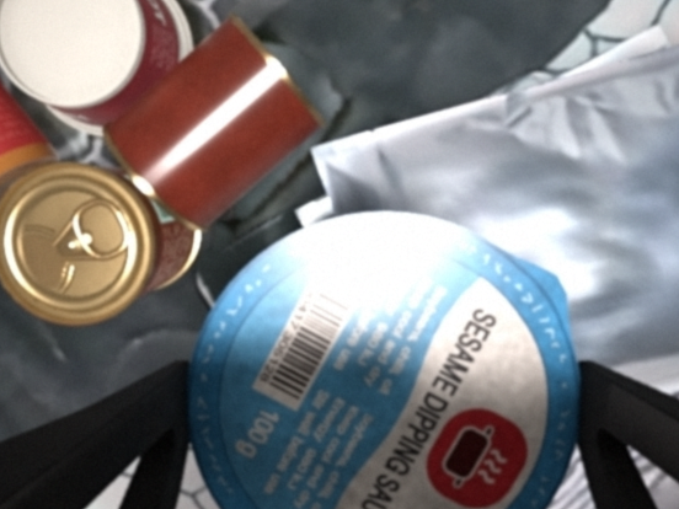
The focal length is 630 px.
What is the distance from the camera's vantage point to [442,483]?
131 mm

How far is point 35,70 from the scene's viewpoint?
0.228m

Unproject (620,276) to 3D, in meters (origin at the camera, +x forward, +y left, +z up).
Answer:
(0.230, -0.104, -0.008)

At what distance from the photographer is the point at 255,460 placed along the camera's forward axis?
13.2cm

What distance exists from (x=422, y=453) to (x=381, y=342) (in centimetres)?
2.5

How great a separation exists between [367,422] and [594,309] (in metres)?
0.137

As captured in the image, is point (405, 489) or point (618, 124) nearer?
point (405, 489)

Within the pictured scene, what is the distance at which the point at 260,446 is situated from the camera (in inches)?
5.16

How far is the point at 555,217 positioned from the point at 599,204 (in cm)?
1.7

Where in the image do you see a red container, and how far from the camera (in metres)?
[118, 285], 0.212 metres

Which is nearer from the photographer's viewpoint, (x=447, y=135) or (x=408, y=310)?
(x=408, y=310)

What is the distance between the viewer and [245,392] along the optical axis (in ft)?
0.426

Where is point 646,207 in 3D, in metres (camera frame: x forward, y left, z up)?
(0.230, -0.114, 0.018)

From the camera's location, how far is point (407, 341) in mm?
128

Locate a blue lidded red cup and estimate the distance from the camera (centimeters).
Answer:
(368, 346), 12.8 centimeters

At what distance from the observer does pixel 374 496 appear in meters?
0.132

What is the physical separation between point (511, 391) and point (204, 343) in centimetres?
6.4

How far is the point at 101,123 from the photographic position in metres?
0.254

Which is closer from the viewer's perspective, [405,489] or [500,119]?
[405,489]
